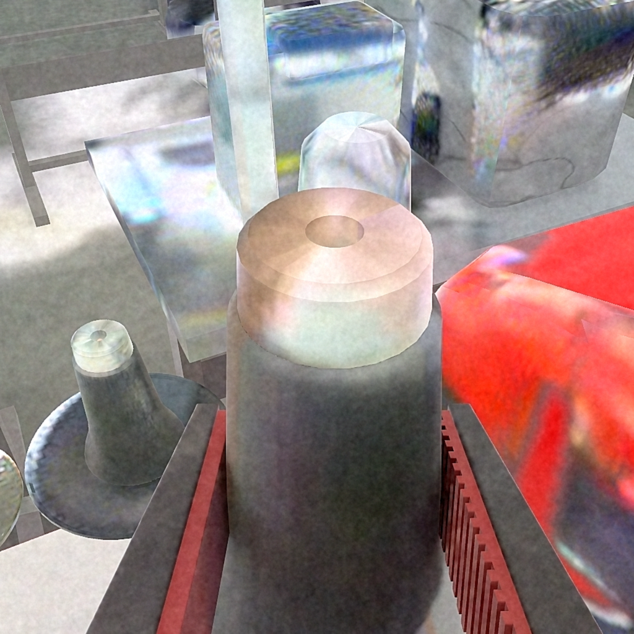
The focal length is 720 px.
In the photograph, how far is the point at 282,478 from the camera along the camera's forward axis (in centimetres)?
11.8

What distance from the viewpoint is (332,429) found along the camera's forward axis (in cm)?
10.9

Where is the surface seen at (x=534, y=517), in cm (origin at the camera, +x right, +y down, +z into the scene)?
(3.4, 3.2, 11.4)

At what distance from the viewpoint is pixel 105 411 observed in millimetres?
409

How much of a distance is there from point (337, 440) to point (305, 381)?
1.2 centimetres

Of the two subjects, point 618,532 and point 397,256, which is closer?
point 397,256

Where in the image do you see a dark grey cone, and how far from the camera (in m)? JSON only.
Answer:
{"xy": [120, 442], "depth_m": 0.426}

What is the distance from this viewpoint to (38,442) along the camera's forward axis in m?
0.47

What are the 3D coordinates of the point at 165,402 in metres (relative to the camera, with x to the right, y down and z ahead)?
(-0.105, 0.060, 0.498)

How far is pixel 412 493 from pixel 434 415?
0.01 metres

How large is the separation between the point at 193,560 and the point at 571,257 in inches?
15.80

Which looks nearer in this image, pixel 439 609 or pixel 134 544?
pixel 134 544

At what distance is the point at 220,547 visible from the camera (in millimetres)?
130

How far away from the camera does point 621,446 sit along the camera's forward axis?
0.35 meters

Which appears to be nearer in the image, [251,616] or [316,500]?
[316,500]

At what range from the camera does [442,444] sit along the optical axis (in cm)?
14.1

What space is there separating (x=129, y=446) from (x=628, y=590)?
0.29 metres

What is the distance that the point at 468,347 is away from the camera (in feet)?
1.52
